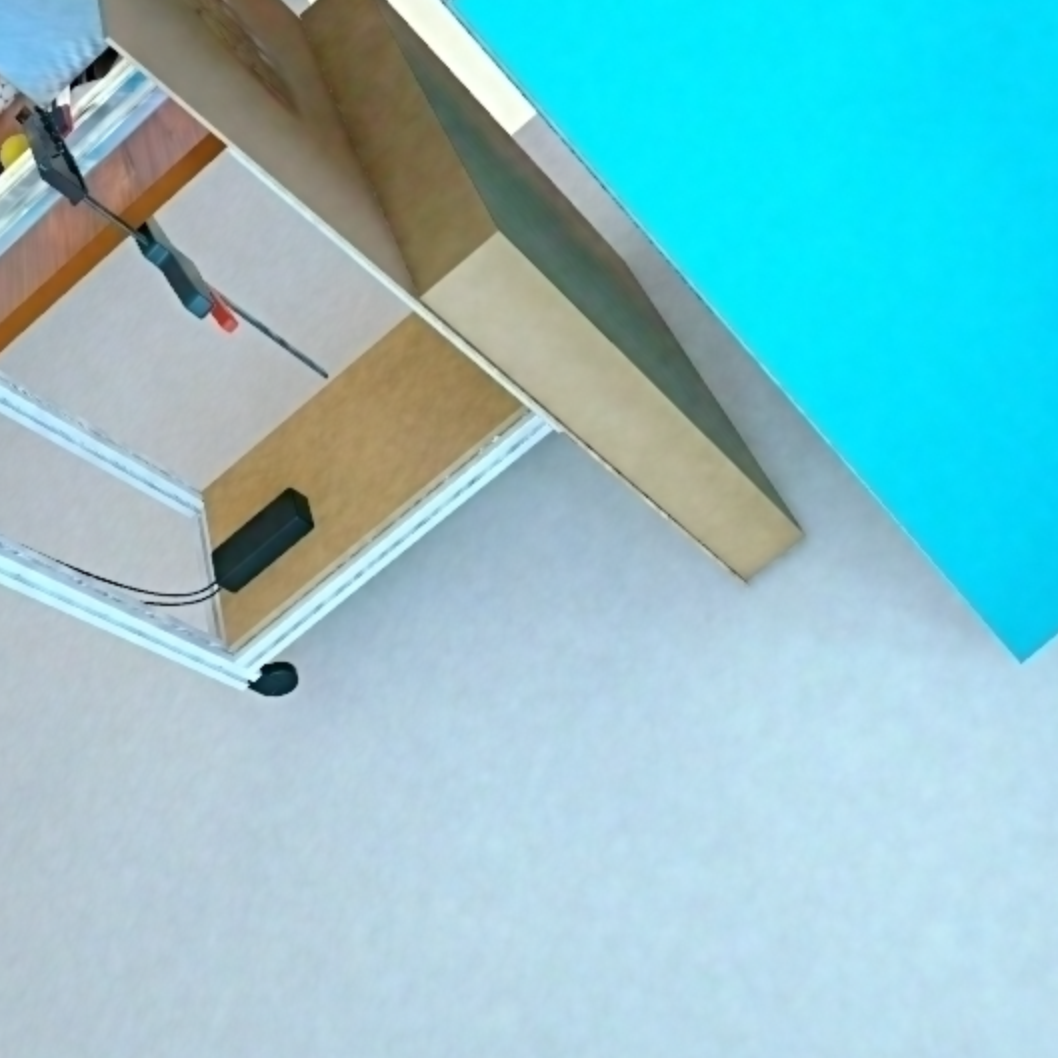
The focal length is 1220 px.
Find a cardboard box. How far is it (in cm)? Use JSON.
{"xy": [625, 395], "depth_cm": 118.6}
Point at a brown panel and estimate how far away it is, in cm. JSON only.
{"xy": [199, 29], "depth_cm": 101.4}
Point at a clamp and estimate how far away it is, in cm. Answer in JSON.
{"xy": [153, 245], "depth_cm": 104.9}
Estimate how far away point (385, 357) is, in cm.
183.7
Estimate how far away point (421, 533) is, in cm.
166.7
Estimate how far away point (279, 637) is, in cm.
169.1
